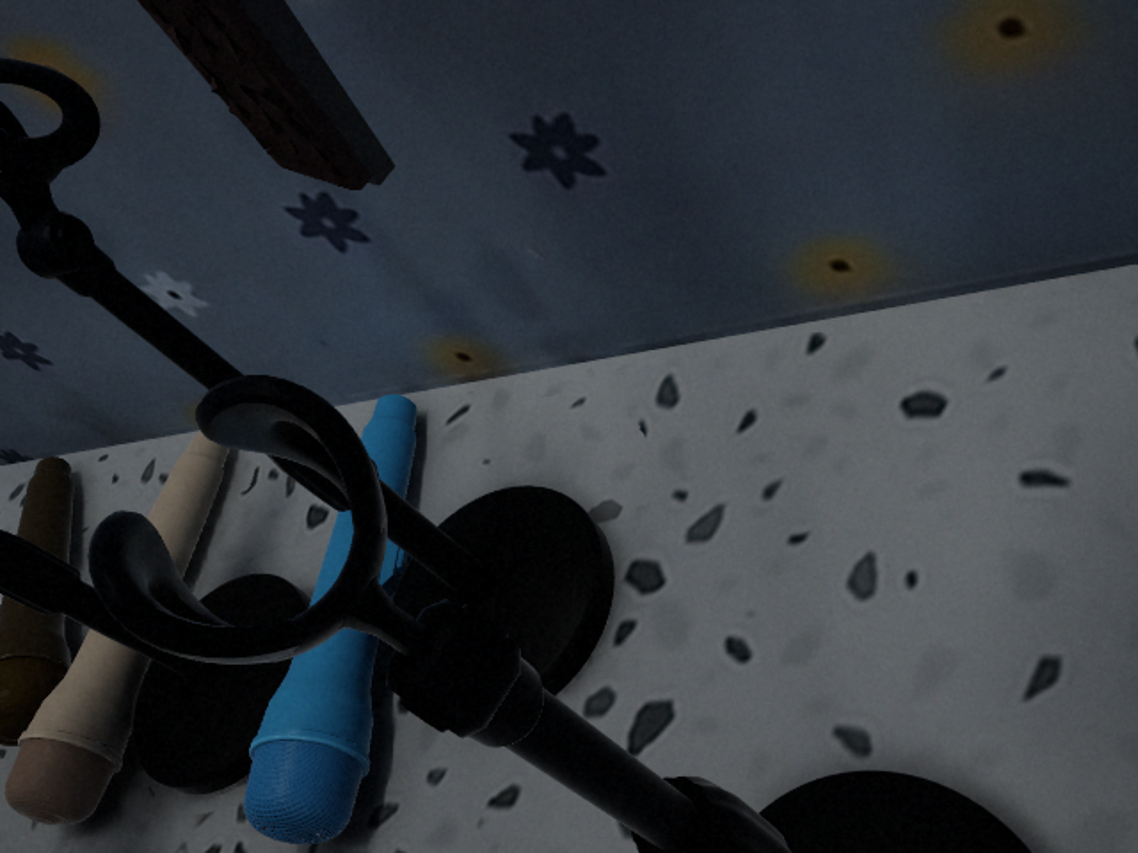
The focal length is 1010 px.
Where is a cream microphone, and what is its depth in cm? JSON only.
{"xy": [63, 766], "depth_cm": 48.8}
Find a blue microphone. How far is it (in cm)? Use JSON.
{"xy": [287, 777], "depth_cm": 40.3}
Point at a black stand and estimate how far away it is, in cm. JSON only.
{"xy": [873, 811], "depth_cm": 31.4}
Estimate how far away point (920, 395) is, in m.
0.41
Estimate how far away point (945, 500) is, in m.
0.38
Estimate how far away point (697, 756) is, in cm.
37.2
